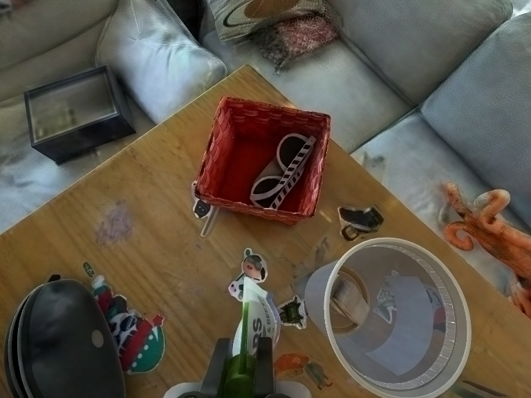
Q: How far left/right must the TCP travel to sit in line with the translucent plastic container seen at (398, 318), in m?
A: Best guess: 0.151 meters right.
Q: What depth does the camera see the white sunglasses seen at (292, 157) at, in m?
A: Roughly 0.347 meters from the viewpoint.
Q: Based on the wrist camera image, which vertical direction must the end effector shift to point directly at the white sunglasses?
A: Needs to go up.
Q: If the gripper moves 0.074 meters in the direction it points, is it still short of the translucent plastic container seen at (398, 318), or not? Return a boolean.
A: True
Q: Check: the white sunglasses lies to the left of the end effector? Return a boolean.
A: False
